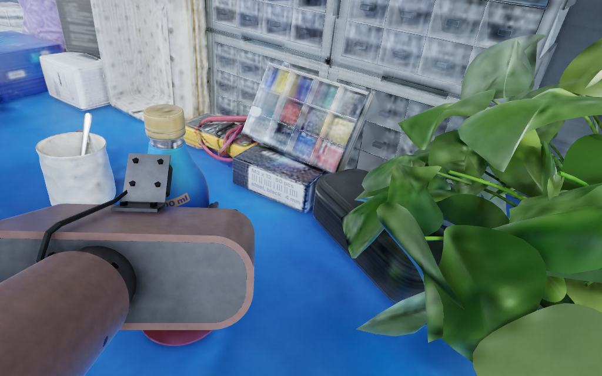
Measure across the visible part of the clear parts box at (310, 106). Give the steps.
Actual size ~ 13.0 cm
Edge pixels: (291, 156), (322, 78)
Size in pixels = sqrt((322 - 291)**2 + (156 - 78)**2) = 84 px
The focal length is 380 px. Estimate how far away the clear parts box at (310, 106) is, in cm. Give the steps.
Depth = focal length * actual size / size in pixels = 380 * 13.0 / 84 = 58.8 cm
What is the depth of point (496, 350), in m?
0.22
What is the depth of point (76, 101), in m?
0.82
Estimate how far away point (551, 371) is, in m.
0.19
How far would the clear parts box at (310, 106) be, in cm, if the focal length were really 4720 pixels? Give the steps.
Depth = focal length * actual size / size in pixels = 4720 * 13.0 / 84 = 730.5 cm
